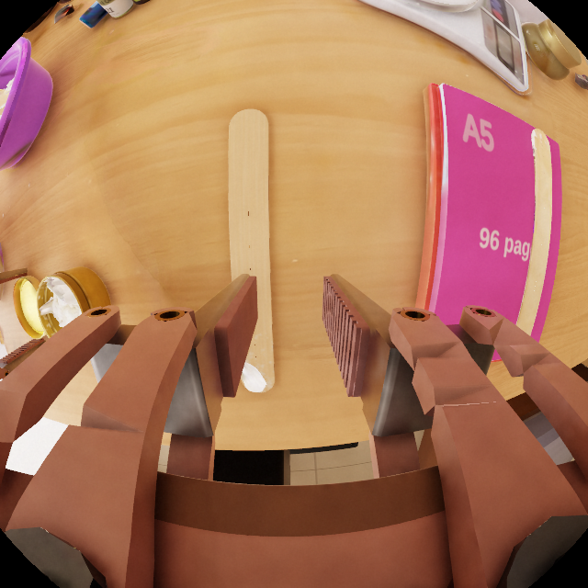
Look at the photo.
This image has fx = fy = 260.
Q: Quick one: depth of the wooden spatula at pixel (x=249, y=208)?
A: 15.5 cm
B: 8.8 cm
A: A
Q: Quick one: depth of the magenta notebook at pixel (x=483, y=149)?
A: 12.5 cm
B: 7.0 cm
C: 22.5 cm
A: A
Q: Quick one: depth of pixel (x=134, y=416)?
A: 1.9 cm
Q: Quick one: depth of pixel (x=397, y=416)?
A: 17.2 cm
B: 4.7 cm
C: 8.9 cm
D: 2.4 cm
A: B
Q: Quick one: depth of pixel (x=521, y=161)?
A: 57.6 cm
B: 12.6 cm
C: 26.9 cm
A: B
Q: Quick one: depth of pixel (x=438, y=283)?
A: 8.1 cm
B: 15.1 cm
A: B
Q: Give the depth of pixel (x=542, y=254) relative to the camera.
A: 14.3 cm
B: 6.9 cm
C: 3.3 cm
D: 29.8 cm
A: A
